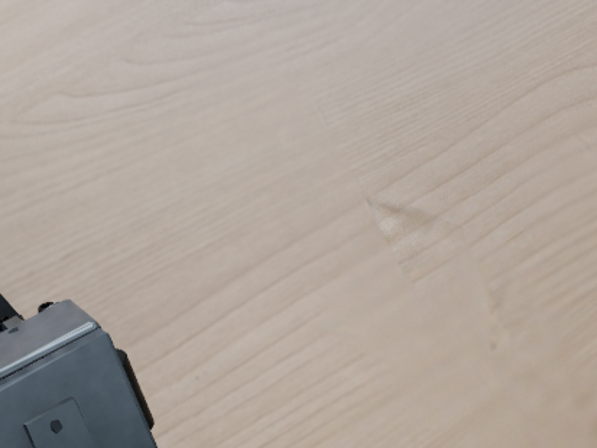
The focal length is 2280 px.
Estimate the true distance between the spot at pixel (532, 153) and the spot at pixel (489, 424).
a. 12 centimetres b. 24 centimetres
a. 12 centimetres
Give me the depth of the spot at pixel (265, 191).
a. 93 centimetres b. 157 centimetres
a. 93 centimetres
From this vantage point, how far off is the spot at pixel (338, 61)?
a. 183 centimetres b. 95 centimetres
b. 95 centimetres
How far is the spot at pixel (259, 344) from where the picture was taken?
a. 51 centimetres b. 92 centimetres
b. 92 centimetres
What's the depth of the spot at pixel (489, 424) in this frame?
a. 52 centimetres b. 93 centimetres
b. 93 centimetres
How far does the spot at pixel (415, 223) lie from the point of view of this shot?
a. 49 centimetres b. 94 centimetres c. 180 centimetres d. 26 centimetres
b. 94 centimetres
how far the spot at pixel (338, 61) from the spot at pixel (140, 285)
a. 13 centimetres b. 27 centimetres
a. 13 centimetres
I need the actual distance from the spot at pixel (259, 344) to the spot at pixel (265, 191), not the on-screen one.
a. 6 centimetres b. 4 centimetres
a. 6 centimetres
